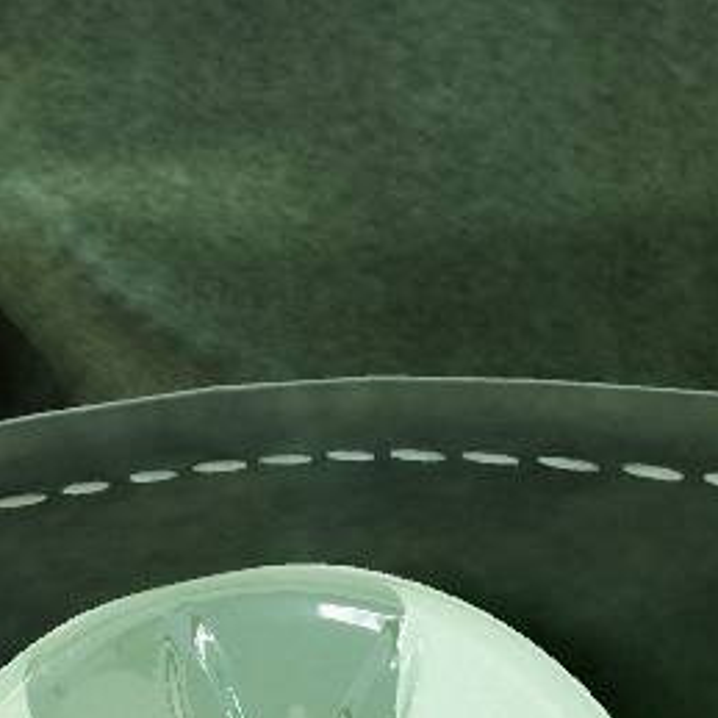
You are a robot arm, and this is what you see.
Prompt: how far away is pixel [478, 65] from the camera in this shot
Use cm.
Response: 28.8 cm.

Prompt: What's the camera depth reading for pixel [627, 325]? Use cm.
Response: 32.2 cm.

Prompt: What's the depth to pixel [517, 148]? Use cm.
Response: 30.0 cm.

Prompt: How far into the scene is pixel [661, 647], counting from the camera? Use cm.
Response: 18.1 cm.

